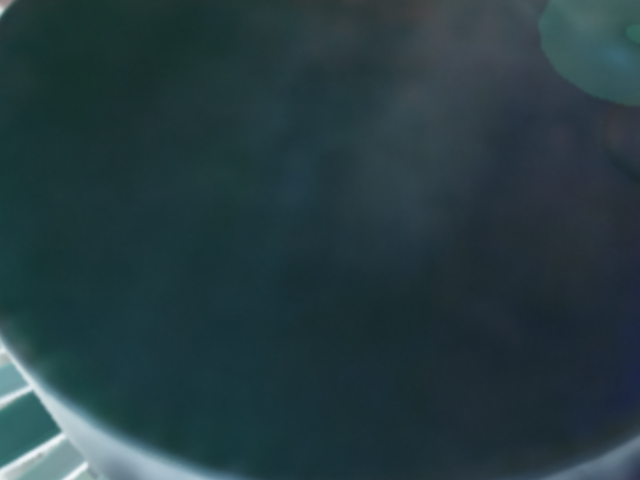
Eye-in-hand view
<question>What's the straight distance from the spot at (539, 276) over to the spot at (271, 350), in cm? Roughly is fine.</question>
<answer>Approximately 2 centimeters.</answer>
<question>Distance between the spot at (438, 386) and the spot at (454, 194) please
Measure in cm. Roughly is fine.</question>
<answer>Approximately 2 centimeters.</answer>
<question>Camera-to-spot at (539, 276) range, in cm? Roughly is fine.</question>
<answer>Approximately 11 centimeters.</answer>
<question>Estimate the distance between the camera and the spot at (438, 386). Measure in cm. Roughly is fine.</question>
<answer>Approximately 11 centimeters.</answer>
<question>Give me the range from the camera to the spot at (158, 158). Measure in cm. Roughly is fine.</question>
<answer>Approximately 12 centimeters.</answer>
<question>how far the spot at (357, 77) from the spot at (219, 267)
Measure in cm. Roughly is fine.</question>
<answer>Approximately 2 centimeters.</answer>
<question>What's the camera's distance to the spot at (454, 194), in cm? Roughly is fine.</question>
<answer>Approximately 12 centimeters.</answer>
